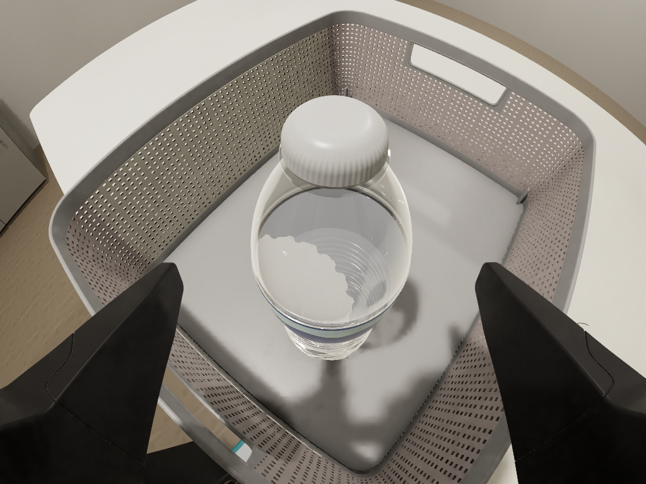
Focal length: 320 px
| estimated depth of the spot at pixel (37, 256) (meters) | 1.178 |
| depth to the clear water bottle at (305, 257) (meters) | 0.086 |
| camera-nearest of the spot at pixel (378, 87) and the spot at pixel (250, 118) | spot at pixel (250, 118) |
